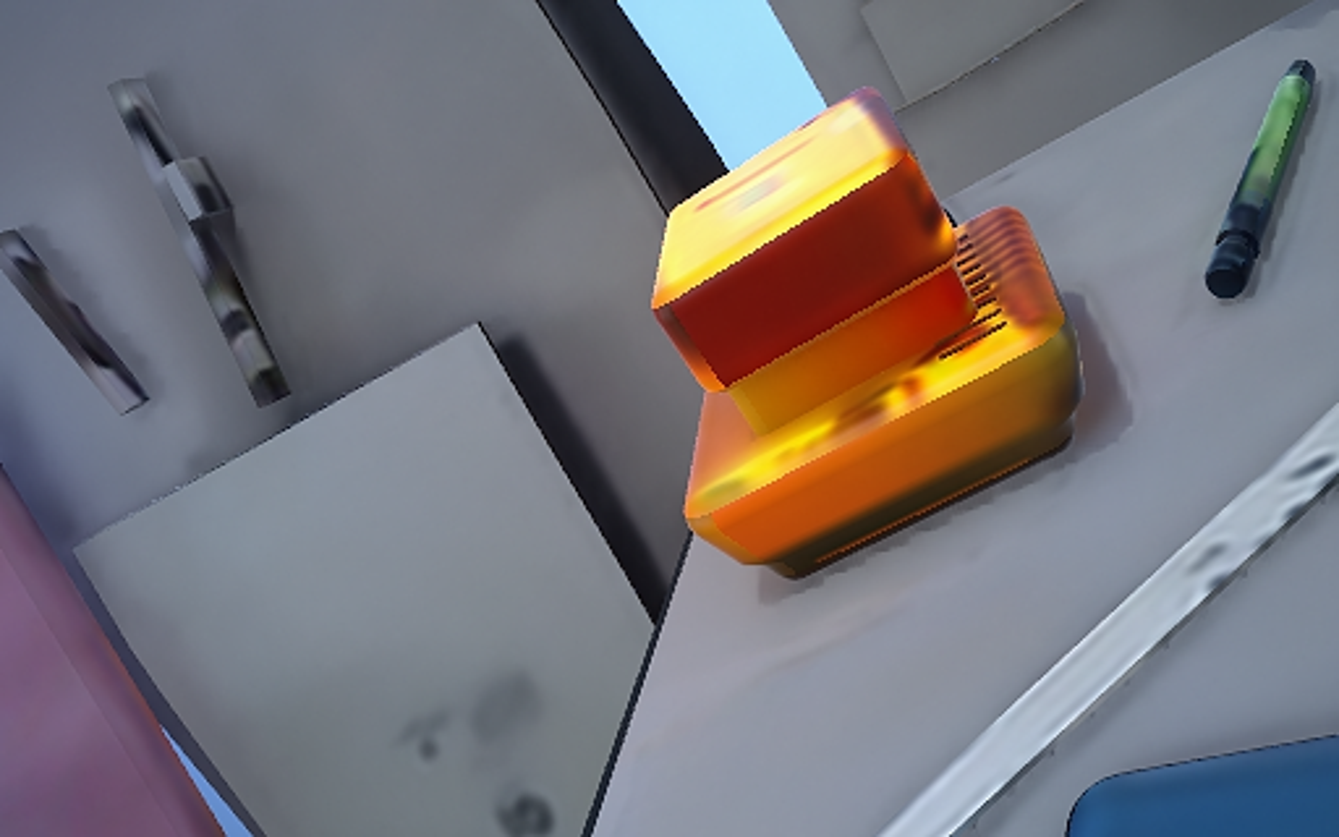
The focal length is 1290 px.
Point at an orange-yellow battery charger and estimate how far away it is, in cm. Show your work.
Pixel: (1021, 349)
Edge pixels: (685, 500), (1066, 310)
Apparent size = √((1066 - 685)² + (500 - 310)²) = 426 px
True size ≈ 12.0 cm
Depth = focal length × true size / apparent size = 1290 × 12.0 / 426 = 36.3 cm
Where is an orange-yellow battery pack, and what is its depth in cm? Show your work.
Pixel: (793, 299)
Edge pixels: (672, 342), (935, 194)
Apparent size = √((935 - 672)² + (342 - 194)²) = 302 px
True size ≈ 8.3 cm
Depth = focal length × true size / apparent size = 1290 × 8.3 / 302 = 35.5 cm
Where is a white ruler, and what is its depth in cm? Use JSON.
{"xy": [1238, 527], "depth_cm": 29.2}
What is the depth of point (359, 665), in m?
1.820
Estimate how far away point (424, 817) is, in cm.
186.5
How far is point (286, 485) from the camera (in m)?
1.779
